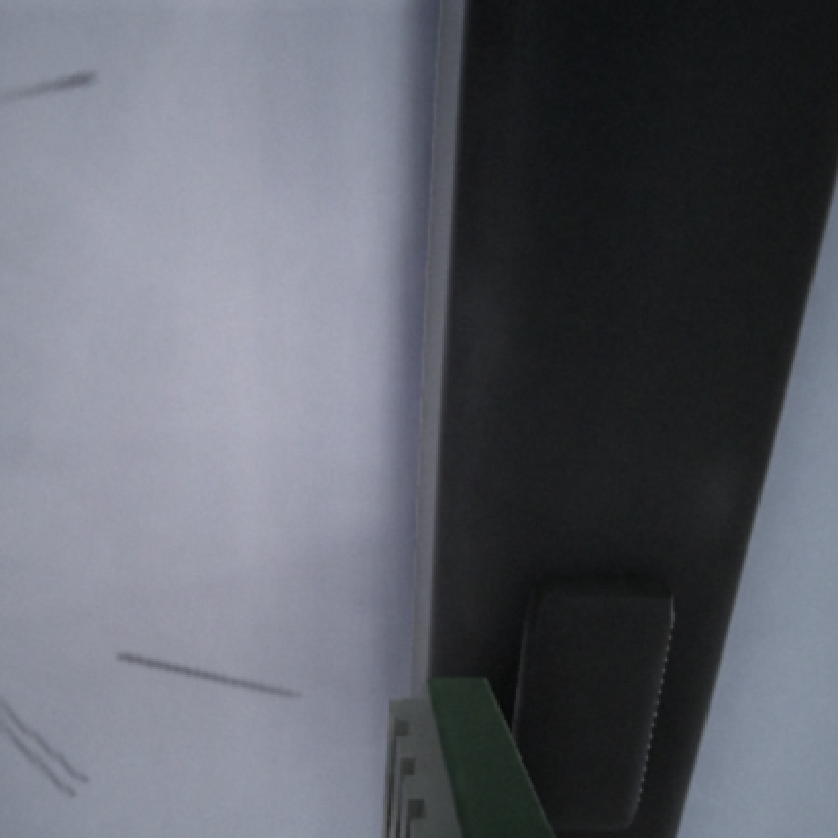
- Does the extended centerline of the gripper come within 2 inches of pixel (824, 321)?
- no
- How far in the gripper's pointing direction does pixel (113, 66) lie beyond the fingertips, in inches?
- Close to 1.1 inches.
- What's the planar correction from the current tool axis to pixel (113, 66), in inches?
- It's 0.1 inches to the left and 2.2 inches up.
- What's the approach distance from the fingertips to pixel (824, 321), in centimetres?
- About 2.8 centimetres.
